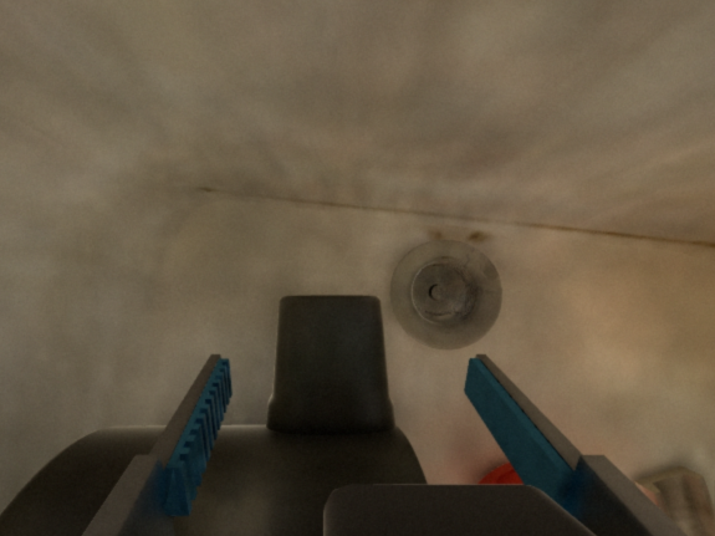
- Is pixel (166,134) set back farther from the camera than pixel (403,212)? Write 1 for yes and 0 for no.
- 0
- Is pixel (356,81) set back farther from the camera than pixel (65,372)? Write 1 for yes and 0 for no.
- 0
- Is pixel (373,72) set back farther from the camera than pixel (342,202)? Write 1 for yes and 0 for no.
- 0
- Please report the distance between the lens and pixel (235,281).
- 20.1 centimetres or so.
